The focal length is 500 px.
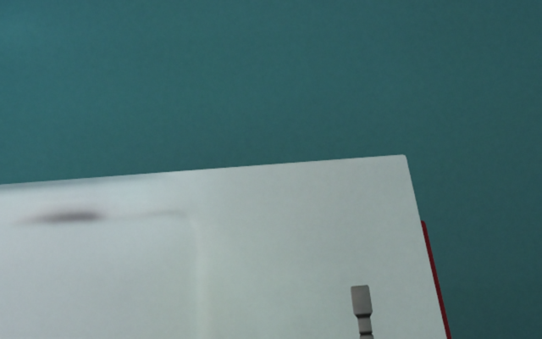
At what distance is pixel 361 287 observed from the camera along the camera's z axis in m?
0.207

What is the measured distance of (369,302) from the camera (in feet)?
0.670

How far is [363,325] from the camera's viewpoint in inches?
7.88

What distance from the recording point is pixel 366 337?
0.197 m

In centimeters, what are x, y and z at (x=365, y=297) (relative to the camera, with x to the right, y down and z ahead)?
(3.9, 5.3, 20.5)

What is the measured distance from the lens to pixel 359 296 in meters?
0.206

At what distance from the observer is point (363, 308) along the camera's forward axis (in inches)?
8.00

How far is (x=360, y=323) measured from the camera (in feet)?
0.658

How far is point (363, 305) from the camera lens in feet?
0.669

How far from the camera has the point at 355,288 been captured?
207 millimetres
